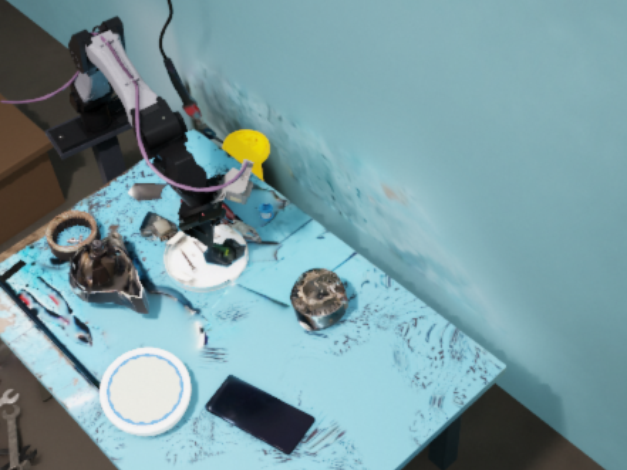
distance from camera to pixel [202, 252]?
About 2.04m.
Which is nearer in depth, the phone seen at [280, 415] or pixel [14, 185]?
The phone seen at [280, 415].
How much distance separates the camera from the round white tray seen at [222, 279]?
About 2.00m.
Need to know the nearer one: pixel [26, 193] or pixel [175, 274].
Pixel [175, 274].
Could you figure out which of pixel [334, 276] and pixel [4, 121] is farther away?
Pixel [4, 121].
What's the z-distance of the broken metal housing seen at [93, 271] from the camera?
About 1.92m.
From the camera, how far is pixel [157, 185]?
About 2.17m.
